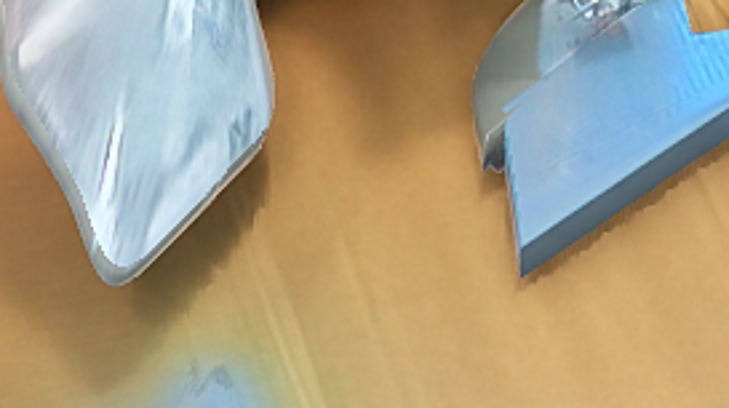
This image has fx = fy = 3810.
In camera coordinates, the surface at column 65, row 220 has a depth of 1.53 m.
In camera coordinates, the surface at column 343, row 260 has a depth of 1.51 m.
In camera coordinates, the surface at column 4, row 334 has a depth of 1.50 m.
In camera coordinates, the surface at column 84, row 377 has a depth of 1.48 m.
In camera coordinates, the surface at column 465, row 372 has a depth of 1.48 m.
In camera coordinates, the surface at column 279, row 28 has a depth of 1.59 m.
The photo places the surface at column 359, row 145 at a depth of 1.55 m.
